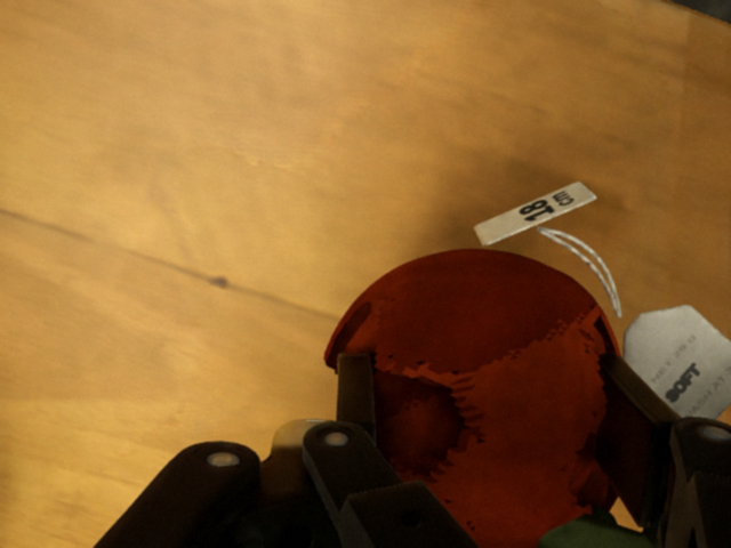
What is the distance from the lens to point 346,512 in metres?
0.097

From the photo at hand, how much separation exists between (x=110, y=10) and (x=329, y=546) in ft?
0.646

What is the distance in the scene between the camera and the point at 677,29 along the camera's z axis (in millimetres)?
241

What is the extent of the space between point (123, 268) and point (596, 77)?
183 millimetres

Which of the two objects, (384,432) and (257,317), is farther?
(257,317)

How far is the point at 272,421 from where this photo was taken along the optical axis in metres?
0.276

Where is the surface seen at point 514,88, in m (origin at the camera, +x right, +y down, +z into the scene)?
(0.052, -0.065, 0.245)

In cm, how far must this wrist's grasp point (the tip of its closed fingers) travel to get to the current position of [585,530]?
3.9

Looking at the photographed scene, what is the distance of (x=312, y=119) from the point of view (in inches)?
9.72

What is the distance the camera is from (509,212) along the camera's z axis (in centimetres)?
17.3

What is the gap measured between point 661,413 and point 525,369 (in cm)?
2.6

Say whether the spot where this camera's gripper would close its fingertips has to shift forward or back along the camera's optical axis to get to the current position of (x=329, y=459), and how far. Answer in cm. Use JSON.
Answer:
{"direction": "back", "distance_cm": 5.5}

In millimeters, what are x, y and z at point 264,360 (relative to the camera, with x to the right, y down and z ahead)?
(-39, 33, 269)

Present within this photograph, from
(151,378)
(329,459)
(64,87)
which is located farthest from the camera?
(151,378)

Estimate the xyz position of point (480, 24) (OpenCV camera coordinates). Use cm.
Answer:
(3.9, -8.5, 24.0)

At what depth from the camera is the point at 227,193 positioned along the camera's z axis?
25.3cm

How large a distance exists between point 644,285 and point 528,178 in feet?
0.201

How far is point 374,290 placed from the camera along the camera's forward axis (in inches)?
6.17

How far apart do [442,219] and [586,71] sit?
71mm

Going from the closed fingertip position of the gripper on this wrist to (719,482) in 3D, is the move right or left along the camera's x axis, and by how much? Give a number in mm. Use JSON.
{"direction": "right", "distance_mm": 23}

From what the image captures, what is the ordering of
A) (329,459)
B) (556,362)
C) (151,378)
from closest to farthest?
(329,459) → (556,362) → (151,378)

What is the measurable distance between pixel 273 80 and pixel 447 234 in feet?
0.270

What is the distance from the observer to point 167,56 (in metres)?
0.241

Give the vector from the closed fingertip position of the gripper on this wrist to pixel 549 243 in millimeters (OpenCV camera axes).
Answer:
(42, -39, 92)

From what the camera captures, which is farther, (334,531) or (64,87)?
(64,87)

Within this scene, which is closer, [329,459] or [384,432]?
[329,459]

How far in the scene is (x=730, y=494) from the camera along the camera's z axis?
95 mm
